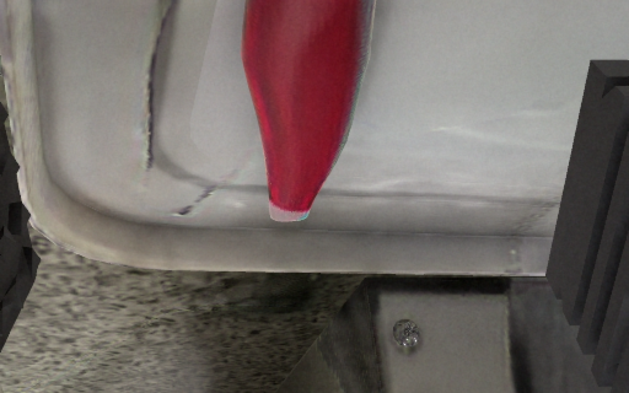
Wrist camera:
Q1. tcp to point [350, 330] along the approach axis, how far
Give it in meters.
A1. ~0.133 m

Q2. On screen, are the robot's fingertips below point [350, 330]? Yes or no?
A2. no

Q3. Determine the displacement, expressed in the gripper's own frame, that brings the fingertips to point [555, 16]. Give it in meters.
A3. 0.055 m to the right, 0.013 m down, 0.091 m forward

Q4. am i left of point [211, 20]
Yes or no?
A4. no

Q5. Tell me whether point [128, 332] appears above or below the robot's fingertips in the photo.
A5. below

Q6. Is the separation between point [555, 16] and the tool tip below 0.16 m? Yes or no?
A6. yes

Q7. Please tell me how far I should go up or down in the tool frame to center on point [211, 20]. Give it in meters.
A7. 0.011 m down

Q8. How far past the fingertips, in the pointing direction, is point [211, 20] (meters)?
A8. ~0.083 m

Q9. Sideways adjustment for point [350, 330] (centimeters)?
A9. 1.7 cm to the right

